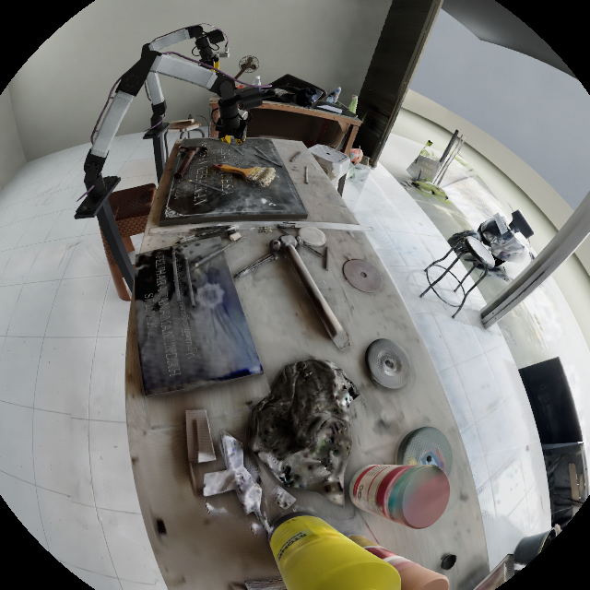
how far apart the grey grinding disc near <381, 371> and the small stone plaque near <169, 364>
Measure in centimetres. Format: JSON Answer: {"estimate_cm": 38.1}
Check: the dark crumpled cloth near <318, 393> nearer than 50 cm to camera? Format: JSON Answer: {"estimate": true}
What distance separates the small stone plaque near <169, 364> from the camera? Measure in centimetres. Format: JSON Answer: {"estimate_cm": 35.3}
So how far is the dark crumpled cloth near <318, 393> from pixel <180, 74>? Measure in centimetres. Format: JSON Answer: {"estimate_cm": 79.1}
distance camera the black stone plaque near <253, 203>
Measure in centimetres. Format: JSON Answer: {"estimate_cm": 63.4}
